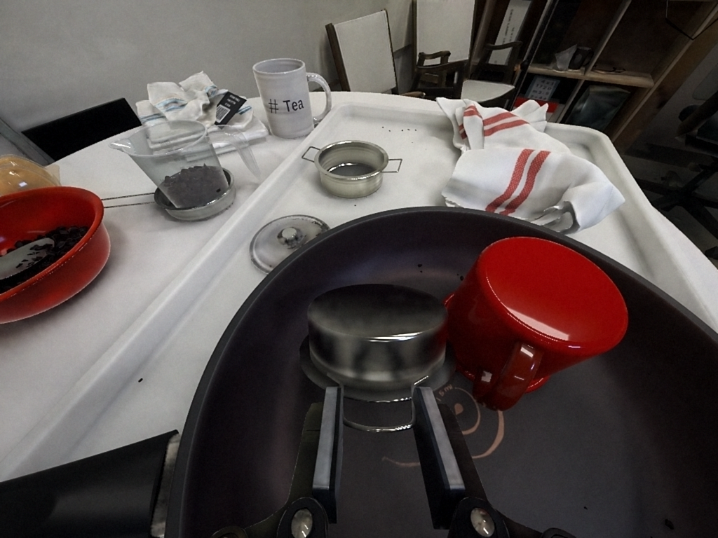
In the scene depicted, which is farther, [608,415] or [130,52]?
[130,52]

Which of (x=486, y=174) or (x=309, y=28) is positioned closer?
(x=486, y=174)

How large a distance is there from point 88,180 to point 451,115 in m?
0.567

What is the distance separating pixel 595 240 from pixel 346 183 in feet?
0.969

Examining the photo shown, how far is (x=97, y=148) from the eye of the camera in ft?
1.374

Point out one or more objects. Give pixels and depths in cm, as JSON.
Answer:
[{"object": "red bowl", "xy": [78, 211], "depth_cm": 26.7}, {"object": "white mug", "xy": [274, 75], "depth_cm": 35.9}, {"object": "steel pot", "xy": [343, 162], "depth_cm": 36.7}, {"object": "metal pot", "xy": [385, 319], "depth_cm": 12.6}, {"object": "clear cup", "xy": [183, 178], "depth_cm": 26.2}, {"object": "red mug", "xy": [503, 317], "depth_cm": 12.9}]

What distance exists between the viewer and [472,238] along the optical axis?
0.755 feet

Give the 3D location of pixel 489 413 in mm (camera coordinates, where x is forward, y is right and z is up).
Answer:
(169, 92, -102)

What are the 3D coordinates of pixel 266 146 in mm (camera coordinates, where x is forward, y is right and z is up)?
(419, -160, 213)

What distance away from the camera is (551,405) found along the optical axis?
17.2 centimetres

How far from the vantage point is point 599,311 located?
12.9 cm

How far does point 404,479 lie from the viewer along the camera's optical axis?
14.8 cm

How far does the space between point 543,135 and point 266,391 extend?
45.9 centimetres

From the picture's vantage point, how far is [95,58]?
0.520m

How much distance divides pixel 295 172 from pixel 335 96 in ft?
1.121

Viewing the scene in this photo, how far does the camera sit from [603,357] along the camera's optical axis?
0.612 ft

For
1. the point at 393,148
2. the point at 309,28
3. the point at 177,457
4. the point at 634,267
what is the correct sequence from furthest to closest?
1. the point at 309,28
2. the point at 393,148
3. the point at 634,267
4. the point at 177,457

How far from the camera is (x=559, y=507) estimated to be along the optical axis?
5.54 inches
